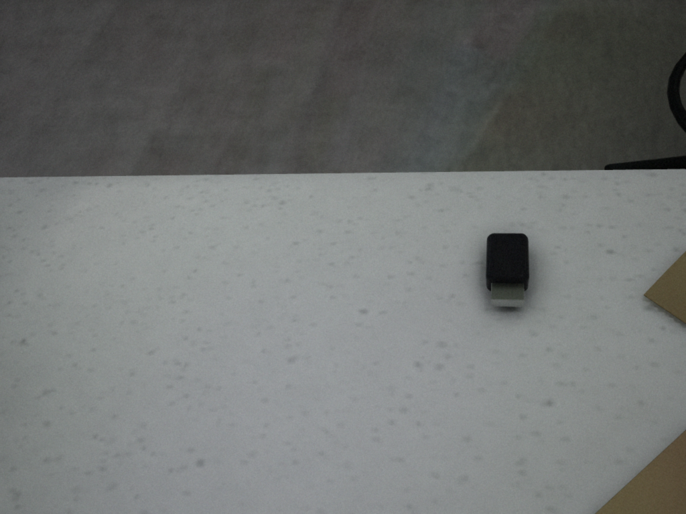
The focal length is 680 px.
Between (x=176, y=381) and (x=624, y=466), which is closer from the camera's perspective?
(x=624, y=466)

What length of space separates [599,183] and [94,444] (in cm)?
22.8

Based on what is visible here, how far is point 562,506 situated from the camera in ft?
0.673

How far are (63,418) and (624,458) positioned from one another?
19.9 cm

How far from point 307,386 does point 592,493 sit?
10.1cm

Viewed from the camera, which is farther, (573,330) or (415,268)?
(415,268)

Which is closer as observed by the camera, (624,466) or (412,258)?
(624,466)

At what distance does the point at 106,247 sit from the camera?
0.317m

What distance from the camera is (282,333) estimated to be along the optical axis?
0.266 metres

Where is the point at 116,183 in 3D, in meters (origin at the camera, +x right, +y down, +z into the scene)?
(-0.116, -0.038, 0.348)

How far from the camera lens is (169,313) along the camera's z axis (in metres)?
0.283

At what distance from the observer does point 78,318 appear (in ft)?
0.952

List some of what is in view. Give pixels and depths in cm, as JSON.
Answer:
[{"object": "small black dongle", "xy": [512, 264], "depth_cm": 25.5}]

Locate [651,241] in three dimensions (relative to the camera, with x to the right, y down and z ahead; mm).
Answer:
(121, -6, 266)

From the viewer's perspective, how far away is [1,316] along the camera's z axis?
0.299m

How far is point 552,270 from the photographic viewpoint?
26.5cm

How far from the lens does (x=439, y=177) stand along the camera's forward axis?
310 mm

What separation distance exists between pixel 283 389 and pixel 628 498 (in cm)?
11.9
